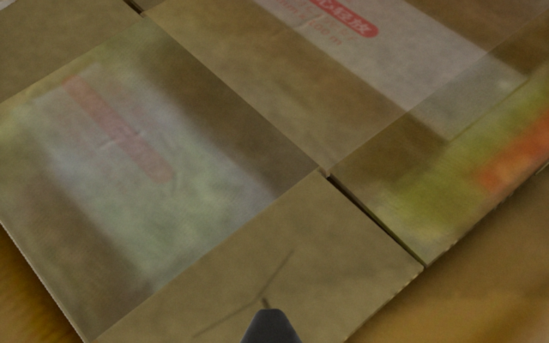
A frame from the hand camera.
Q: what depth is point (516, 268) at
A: approximately 7.2 in
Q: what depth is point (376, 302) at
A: approximately 6.8 in
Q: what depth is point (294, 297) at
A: approximately 6.9 in
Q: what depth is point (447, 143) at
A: approximately 8.0 in
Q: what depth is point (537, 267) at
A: approximately 7.2 in
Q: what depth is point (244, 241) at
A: approximately 7.3 in
